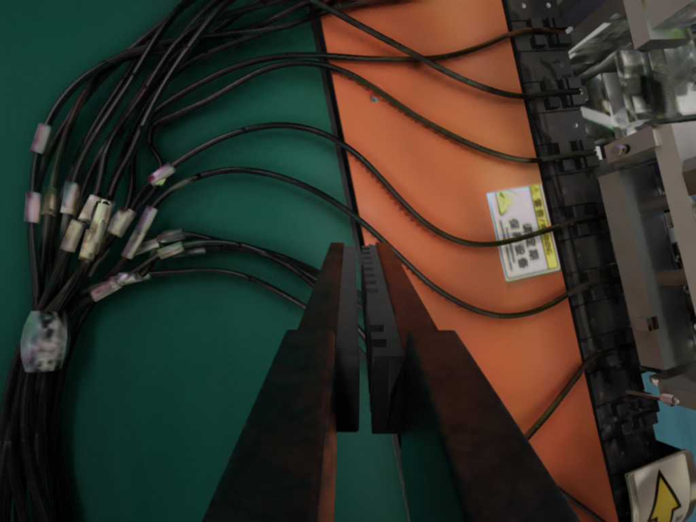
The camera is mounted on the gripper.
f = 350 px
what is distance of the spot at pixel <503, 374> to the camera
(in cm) 24.8
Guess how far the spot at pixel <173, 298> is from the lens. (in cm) 22.1
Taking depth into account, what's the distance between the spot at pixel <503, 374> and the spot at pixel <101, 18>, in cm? 36.3
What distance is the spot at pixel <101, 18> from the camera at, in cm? 22.6
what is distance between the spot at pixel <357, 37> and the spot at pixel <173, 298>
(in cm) 21.9
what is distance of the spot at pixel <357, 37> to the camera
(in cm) 24.8
